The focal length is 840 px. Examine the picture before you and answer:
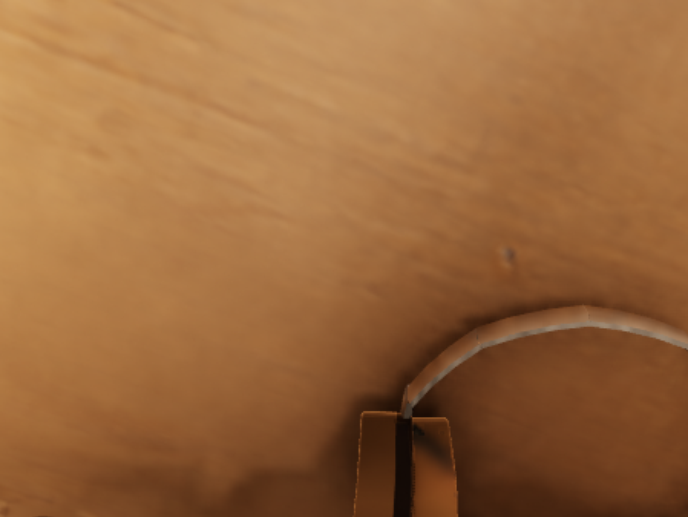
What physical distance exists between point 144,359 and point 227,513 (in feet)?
0.096

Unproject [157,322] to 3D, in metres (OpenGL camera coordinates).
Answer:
(-0.024, -0.008, -0.112)

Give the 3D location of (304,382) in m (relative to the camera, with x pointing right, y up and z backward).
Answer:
(-0.005, -0.017, -0.115)

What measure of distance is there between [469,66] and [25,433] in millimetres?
81

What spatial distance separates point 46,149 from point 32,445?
46 millimetres

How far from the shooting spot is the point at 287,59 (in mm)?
94

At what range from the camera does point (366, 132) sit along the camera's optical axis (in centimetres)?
9.8

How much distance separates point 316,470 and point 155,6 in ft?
0.221

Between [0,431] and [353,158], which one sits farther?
[0,431]

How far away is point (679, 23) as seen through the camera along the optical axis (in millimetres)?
89

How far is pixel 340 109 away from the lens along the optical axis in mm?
97

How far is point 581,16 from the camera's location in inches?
3.53

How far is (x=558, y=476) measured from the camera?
120 millimetres

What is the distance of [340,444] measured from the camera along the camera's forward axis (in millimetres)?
120

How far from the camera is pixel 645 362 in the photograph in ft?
0.362

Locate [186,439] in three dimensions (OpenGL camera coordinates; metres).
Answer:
(-0.022, -0.026, -0.121)

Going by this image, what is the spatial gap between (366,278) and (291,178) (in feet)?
0.053

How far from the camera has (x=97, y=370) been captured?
116 mm
